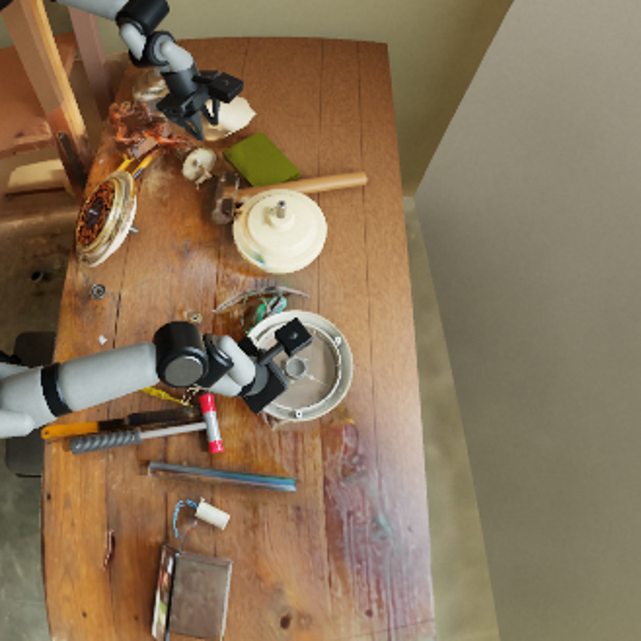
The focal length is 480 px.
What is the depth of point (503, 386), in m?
1.875
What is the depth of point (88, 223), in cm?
77.7
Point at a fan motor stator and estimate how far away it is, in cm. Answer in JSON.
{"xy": [115, 209], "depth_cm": 73.7}
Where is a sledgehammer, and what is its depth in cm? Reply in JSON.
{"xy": [228, 184], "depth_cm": 88.9}
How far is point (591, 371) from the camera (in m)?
2.004
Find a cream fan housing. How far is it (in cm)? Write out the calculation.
Location: (267, 230)
Endpoints: (233, 230), (325, 230)
Span in the image = 325 - 233 = 92 px
Physical span ~ 17.5 cm
Distance = focal length * physical span / span in the image = 480 * 17.5 / 92 = 91.3 cm
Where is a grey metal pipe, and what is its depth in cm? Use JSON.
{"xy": [250, 478], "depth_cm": 76.8}
